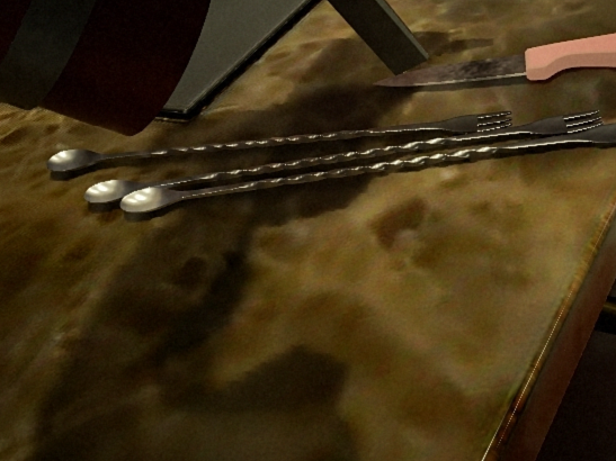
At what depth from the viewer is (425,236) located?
0.39m

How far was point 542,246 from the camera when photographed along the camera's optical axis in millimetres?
368

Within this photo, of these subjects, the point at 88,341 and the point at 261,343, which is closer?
the point at 261,343

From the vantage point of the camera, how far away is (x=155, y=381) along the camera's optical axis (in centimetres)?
36.0

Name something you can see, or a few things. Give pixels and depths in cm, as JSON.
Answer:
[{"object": "knife", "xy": [599, 54], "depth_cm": 46.0}, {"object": "long silver utensil", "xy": [455, 124], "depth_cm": 45.0}]

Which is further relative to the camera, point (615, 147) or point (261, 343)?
point (615, 147)

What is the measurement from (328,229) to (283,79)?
154 mm

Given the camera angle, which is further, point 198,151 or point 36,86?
point 198,151

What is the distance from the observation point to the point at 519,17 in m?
0.53

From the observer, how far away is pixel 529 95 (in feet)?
1.51

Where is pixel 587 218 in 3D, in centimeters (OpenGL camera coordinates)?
(11.7, 0.5, -37.6)

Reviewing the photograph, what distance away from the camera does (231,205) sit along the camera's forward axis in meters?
0.44

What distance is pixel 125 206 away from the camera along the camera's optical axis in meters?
0.46

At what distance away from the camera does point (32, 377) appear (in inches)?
14.91

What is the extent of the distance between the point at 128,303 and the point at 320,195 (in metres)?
0.10

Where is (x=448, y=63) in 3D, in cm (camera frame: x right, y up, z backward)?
(7.9, 9.4, -50.6)

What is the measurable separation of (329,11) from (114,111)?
0.38 m

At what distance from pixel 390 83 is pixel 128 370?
218 mm
